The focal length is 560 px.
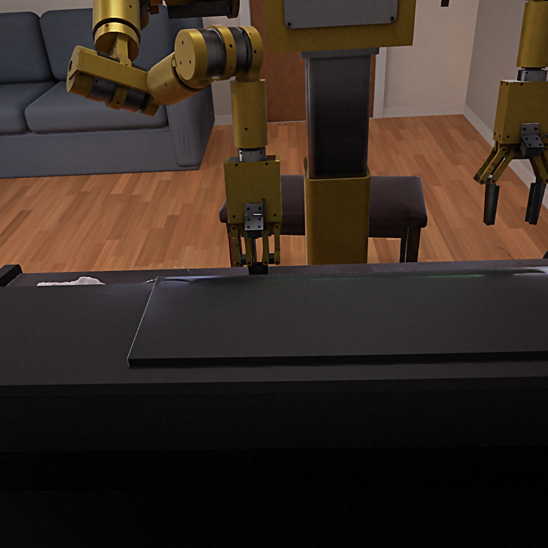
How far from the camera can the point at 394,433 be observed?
0.722 meters

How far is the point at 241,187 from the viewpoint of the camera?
2.725 ft

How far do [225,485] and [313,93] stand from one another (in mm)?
855

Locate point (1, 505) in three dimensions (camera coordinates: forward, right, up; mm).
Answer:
(855, -415, -354)

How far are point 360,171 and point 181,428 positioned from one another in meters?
0.835

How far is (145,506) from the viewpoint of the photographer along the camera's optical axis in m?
0.846

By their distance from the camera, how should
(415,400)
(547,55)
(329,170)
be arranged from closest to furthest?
(415,400) < (547,55) < (329,170)

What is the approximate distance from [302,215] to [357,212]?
42.5 cm

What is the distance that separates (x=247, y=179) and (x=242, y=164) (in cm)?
2.3

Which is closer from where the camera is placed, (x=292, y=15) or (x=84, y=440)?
(x=84, y=440)

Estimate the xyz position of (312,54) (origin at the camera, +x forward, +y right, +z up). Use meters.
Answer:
(1.195, 0.082, 0.468)

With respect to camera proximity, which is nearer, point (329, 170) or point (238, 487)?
point (238, 487)

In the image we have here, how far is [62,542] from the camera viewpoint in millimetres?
904

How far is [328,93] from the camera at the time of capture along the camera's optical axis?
1253mm

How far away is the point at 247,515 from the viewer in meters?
0.851

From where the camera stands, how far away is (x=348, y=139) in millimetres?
1309

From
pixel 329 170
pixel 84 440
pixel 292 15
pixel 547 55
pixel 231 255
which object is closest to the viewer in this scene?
pixel 84 440

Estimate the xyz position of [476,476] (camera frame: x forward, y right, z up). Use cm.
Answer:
(76.5, 27.6, -27.6)

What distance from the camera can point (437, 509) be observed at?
2.724 ft

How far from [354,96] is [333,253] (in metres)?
0.405

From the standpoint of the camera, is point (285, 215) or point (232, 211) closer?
point (232, 211)

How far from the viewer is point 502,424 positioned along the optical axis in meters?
0.708
